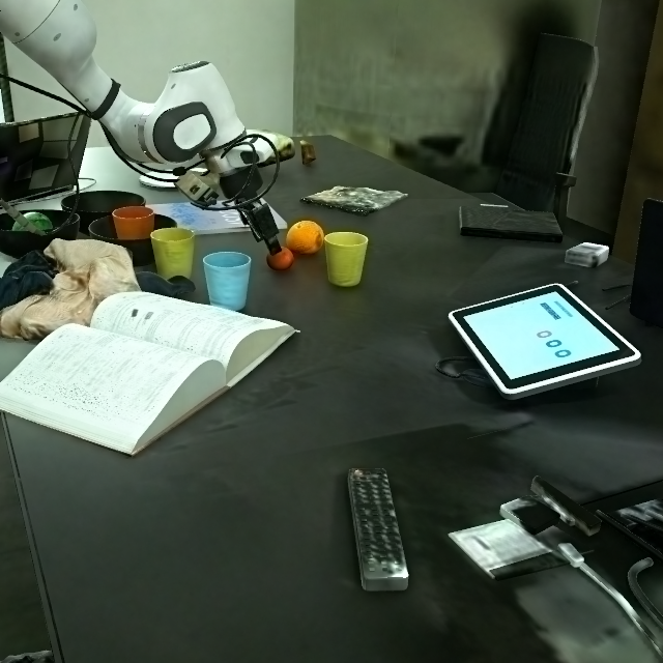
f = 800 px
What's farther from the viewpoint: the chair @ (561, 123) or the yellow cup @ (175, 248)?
the chair
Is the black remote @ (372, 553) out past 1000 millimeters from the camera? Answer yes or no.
no
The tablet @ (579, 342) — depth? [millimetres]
1096 millimeters
